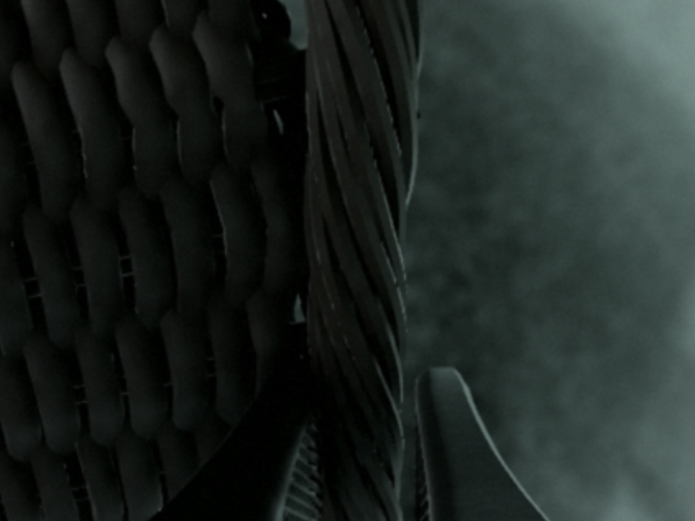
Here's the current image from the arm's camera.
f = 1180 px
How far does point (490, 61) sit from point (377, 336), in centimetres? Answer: 8.5 centimetres
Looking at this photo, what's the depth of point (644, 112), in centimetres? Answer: 18.1 centimetres
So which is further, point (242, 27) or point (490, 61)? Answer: Point (490, 61)
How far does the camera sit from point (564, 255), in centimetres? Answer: 20.4 centimetres
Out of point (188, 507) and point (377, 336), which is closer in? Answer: Point (188, 507)
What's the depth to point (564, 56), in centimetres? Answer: 19.9 centimetres
